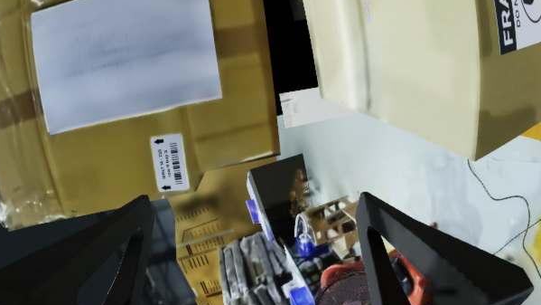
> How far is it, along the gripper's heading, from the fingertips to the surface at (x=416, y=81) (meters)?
Around 0.11 m.
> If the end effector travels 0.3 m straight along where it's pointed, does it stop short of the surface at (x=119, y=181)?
No.
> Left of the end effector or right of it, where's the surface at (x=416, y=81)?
Right.
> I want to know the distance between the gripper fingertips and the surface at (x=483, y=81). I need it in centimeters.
Around 16 cm.
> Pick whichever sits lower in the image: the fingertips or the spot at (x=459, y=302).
The spot at (x=459, y=302).
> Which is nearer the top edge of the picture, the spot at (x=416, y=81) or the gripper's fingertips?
The spot at (x=416, y=81).
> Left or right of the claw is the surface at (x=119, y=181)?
Left.
